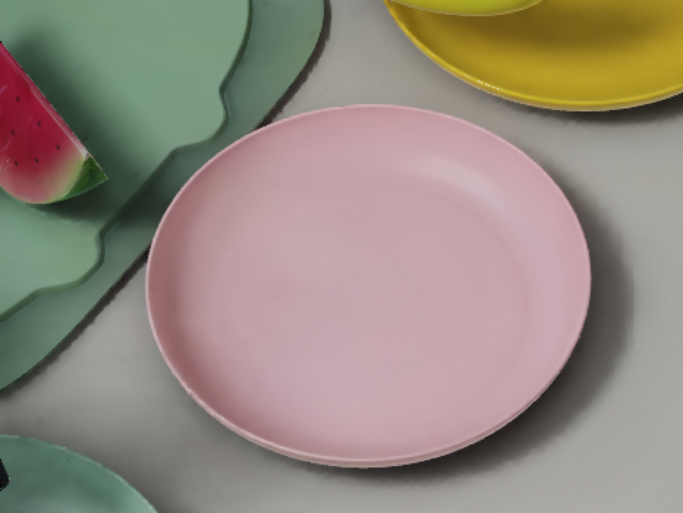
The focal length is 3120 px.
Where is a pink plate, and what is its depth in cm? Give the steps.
Location: (384, 323)
Opposite edges: (145, 285), (590, 285)
Size in the image = 590 - 145 = 445 px
Real size ≈ 19.3 cm
Distance = focal length · real size / size in the image = 3120 · 19.3 / 445 = 135.3 cm
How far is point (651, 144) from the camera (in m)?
1.42
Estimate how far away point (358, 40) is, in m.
1.46
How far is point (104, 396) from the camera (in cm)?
134.2
